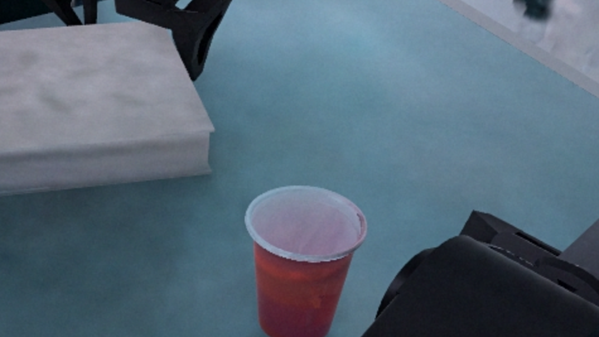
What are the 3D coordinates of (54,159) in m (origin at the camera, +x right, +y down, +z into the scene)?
(-0.174, -0.006, 0.931)

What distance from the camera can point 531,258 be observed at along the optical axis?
0.519 meters

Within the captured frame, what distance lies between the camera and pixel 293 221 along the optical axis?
840 millimetres

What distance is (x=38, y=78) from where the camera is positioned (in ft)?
3.249

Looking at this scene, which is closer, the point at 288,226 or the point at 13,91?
the point at 288,226

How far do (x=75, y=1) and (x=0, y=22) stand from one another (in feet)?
0.396

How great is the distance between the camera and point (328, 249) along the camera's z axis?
2.766ft

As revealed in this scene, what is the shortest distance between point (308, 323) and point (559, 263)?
0.368 metres

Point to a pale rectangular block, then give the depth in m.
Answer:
[38, 138], 0.924 m

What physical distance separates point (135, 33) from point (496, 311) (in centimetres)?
69.6

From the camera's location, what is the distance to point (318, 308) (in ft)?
2.657

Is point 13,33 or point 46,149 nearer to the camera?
point 46,149

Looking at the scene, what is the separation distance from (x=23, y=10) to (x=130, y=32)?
10.51 inches

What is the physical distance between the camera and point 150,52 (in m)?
1.039

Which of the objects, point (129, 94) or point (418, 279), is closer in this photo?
point (418, 279)

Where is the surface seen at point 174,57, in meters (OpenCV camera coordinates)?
(-0.098, -0.087, 1.036)

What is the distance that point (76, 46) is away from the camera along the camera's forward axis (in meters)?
1.036

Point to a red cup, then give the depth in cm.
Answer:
(304, 239), 84.7 cm

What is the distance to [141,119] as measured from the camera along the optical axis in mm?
957
